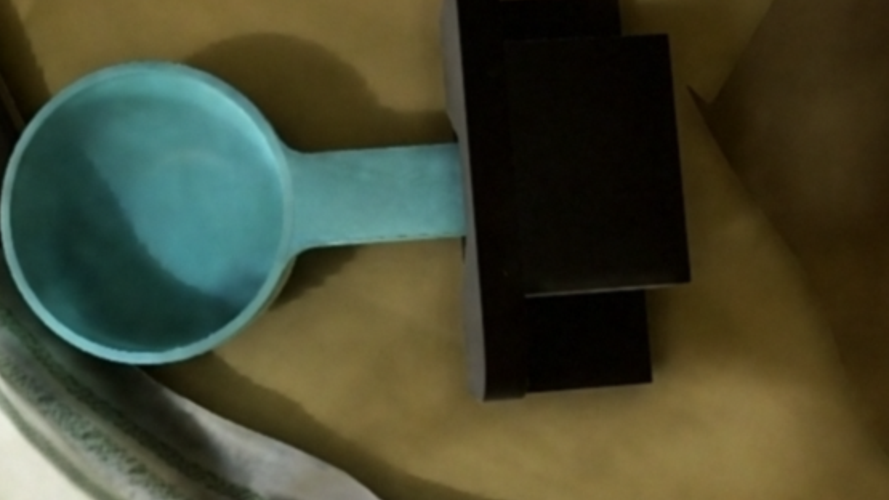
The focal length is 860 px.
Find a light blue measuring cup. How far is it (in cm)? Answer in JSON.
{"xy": [156, 186], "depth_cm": 23.3}
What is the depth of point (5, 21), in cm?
24.2
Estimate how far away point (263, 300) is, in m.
0.200
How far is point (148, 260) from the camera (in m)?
0.233
